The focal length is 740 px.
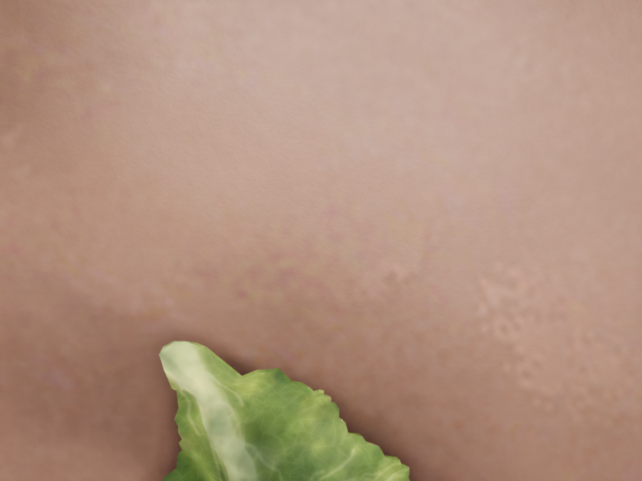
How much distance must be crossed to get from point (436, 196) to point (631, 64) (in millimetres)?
62

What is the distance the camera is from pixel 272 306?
20.0 centimetres

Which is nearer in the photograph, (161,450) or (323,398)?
(323,398)

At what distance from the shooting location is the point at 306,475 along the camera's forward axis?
0.588 feet

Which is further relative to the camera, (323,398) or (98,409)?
(98,409)

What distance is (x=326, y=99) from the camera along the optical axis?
0.640ft

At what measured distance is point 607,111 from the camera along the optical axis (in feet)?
0.648

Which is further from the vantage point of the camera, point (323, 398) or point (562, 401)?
point (562, 401)

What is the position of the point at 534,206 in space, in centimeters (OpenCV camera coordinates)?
(5.7, -0.9, 19.9)

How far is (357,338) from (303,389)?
1.34 inches

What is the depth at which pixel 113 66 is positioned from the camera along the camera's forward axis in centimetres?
19.3

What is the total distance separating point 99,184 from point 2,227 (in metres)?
0.028

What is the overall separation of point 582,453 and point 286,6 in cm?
14.6

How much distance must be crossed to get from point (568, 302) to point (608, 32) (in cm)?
7.3

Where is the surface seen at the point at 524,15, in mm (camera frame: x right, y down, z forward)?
(53, -59, 194)

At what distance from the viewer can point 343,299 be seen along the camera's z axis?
200mm

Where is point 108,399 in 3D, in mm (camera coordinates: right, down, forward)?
(-58, 43, 201)

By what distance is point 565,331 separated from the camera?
0.203 meters

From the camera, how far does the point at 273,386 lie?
0.574 feet

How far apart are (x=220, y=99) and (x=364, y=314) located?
69mm

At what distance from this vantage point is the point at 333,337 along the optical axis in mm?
201
